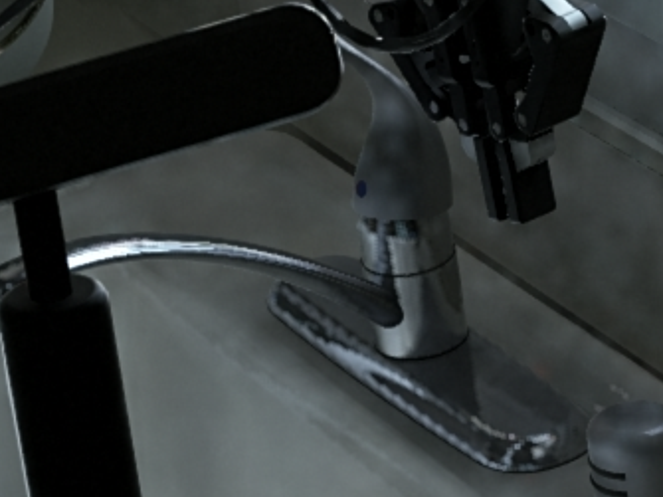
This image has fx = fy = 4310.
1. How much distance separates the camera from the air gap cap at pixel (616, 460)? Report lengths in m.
~1.87 meters
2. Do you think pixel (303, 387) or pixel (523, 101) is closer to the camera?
Pixel (523, 101)
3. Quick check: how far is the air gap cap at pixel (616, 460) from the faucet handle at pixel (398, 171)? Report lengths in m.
~0.21 meters
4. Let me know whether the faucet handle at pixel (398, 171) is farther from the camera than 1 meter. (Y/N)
Y
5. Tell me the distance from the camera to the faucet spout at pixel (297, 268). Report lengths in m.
~1.98 meters
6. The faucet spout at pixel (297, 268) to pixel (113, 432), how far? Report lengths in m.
~0.82 meters
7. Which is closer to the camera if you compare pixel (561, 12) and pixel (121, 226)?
Pixel (561, 12)
